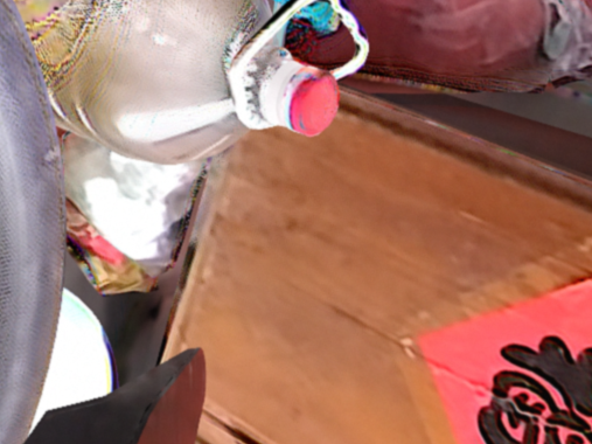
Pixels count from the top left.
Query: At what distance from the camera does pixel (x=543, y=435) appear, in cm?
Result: 62.6 cm.
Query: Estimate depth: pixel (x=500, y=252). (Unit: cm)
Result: 64.0 cm.
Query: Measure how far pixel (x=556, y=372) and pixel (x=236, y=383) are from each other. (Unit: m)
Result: 0.283 m.
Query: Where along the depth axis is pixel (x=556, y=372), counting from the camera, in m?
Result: 0.619 m.
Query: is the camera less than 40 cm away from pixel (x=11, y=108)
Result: Yes.
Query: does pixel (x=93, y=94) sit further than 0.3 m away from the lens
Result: Yes.
